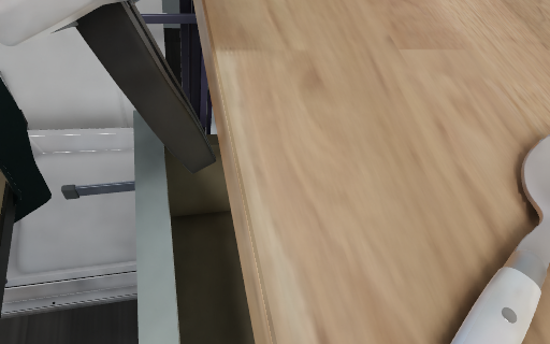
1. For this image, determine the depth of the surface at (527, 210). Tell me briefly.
Approximately 6.0 inches.
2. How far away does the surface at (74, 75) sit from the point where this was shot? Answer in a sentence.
It's roughly 35.0 inches from the lens.
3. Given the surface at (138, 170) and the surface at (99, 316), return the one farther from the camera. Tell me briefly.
the surface at (99, 316)
